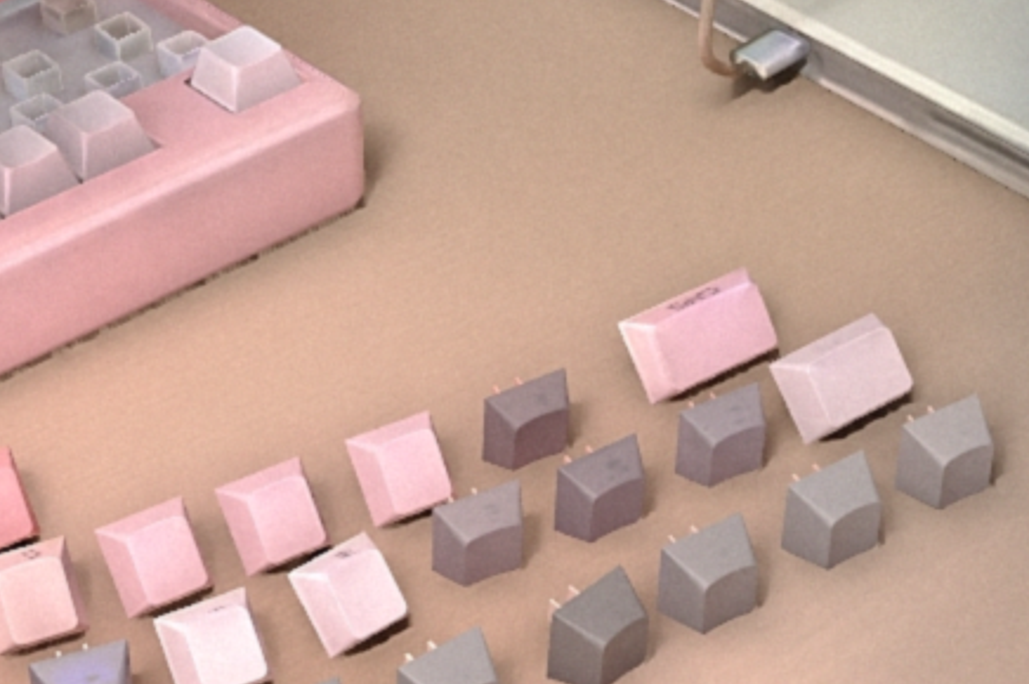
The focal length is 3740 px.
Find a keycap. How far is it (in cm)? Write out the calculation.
Position in the image: (949, 472)
Edges: (897, 467), (993, 442)
Apparent span = √((993 - 897)² + (467 - 442)²) = 99 px
True span ≈ 2.0 cm
Depth = focal length × true span / apparent span = 3740 × 2.0 / 99 = 75.6 cm
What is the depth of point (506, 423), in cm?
74.8
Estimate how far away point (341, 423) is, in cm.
76.9
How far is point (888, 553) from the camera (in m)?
0.741
